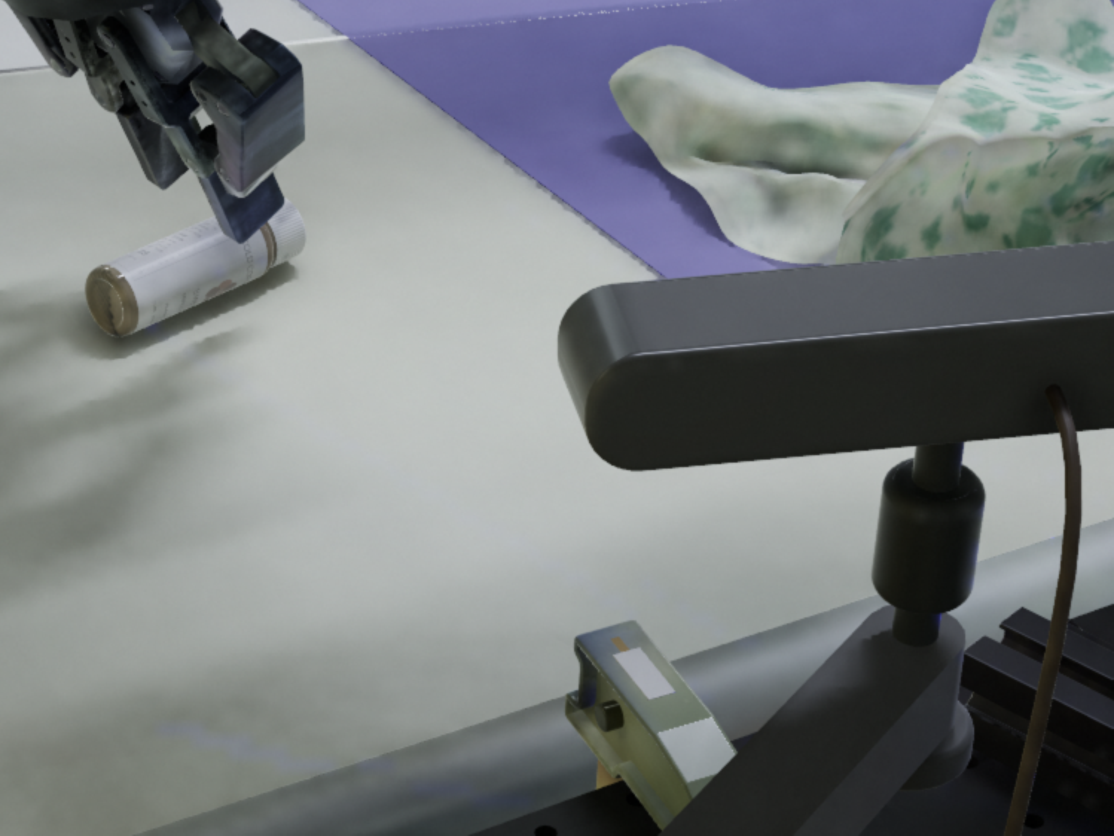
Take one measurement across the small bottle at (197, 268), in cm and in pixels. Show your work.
Real span ≈ 2.4 cm
Edges: (180, 230), (210, 298)
Apparent span = √((210 − 180)² + (298 − 230)²) = 74 px
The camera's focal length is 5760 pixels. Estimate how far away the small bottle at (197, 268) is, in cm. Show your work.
Distance from the camera = focal length × real span / apparent span = 5760 × 2.4 / 74 = 186.8 cm
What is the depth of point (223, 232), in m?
1.831
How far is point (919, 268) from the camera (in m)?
1.314
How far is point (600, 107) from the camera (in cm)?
197.0
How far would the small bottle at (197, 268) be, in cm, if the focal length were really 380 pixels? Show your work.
Distance from the camera = focal length × real span / apparent span = 380 × 2.4 / 74 = 12.3 cm
